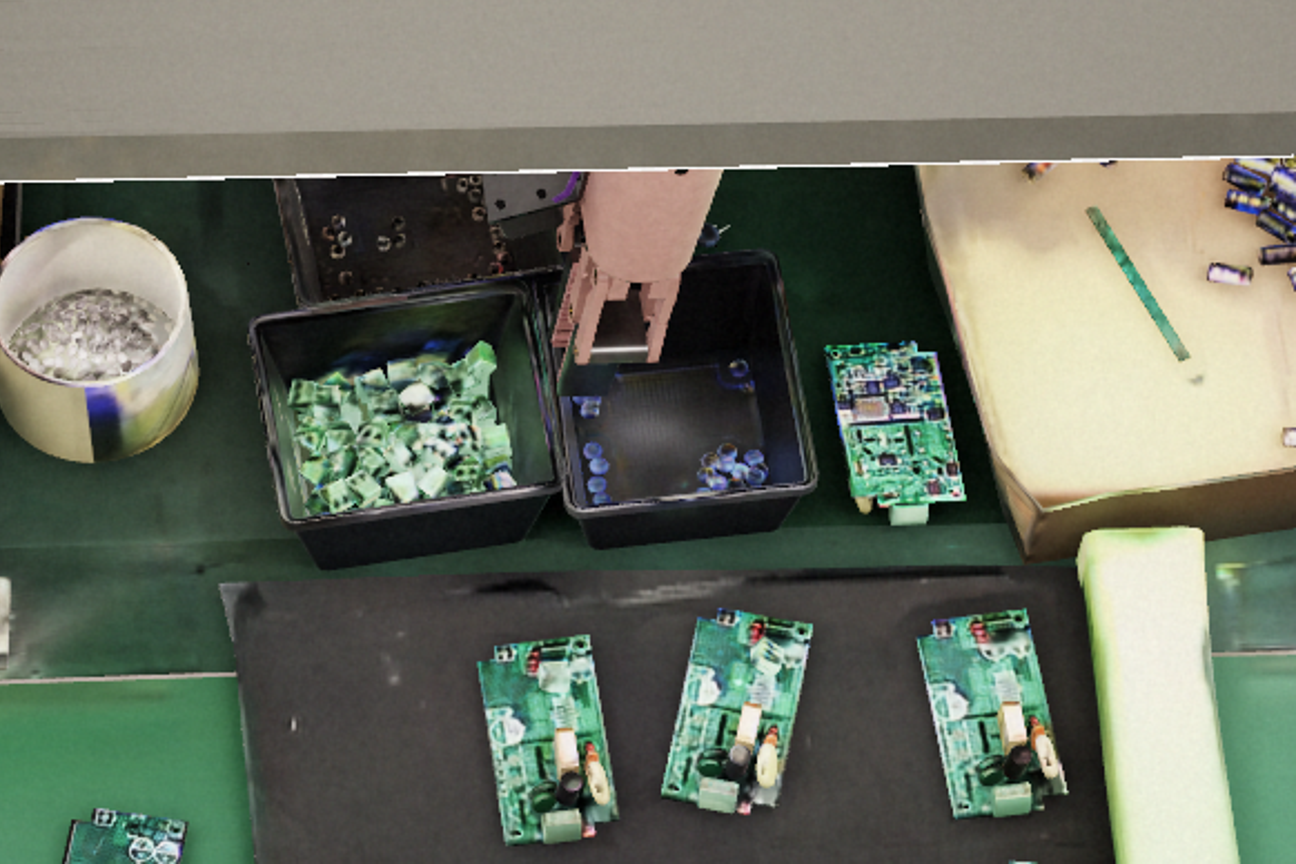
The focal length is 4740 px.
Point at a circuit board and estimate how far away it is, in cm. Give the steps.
Position in the image: (731, 715)
Endpoints: (681, 701), (793, 723)
Size in the image = √((793 - 681)² + (723 - 701)²) = 114 px
Actual size ≈ 4.5 cm
Depth = focal length × actual size / size in the image = 4740 × 4.5 / 114 = 187.1 cm
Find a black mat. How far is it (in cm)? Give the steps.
Position in the image: (375, 727)
Endpoints: (240, 714), (1097, 714)
Size in the image = 1097 - 240 = 857 px
Actual size ≈ 34.0 cm
Depth = focal length × actual size / size in the image = 4740 × 34.0 / 857 = 188.1 cm
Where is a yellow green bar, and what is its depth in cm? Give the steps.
Position in the image: (1141, 651)
Endpoints: (1097, 704), (1215, 690)
Size in the image = √((1215 - 1097)² + (704 - 690)²) = 119 px
Actual size ≈ 4.6 cm
Depth = focal length × actual size / size in the image = 4740 × 4.6 / 119 = 183.2 cm
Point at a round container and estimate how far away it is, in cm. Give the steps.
Position in the image: (54, 250)
Endpoints: (80, 218), (105, 460)
Size in the image = √((105 - 80)² + (460 - 218)²) = 243 px
Actual size ≈ 10.0 cm
Depth = focal length × actual size / size in the image = 4740 × 10.0 / 243 = 195.1 cm
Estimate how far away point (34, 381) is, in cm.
190.8
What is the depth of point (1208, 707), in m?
1.853
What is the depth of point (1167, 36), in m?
1.204
